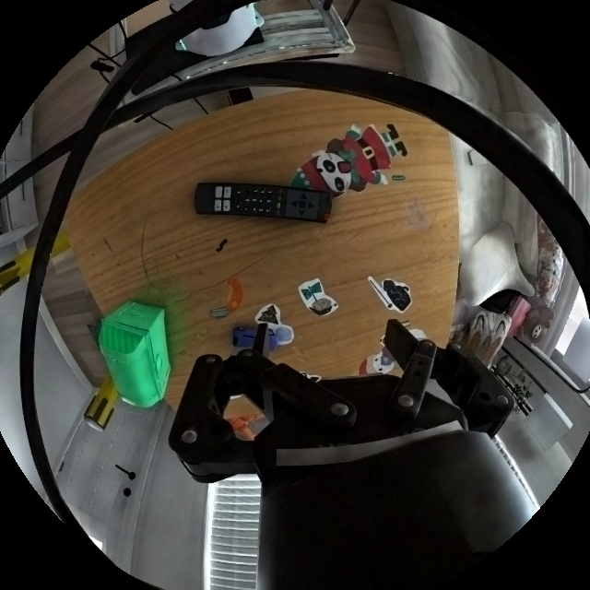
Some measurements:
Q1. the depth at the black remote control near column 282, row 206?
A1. ~23.2 centimetres

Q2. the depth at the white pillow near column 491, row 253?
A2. ~76.6 centimetres

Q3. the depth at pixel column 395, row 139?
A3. ~21.6 centimetres

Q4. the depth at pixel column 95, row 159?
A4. ~78.8 centimetres

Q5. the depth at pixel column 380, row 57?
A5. ~70.2 centimetres

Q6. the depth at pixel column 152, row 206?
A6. ~22.6 centimetres

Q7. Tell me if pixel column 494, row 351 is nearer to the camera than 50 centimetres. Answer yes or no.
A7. No

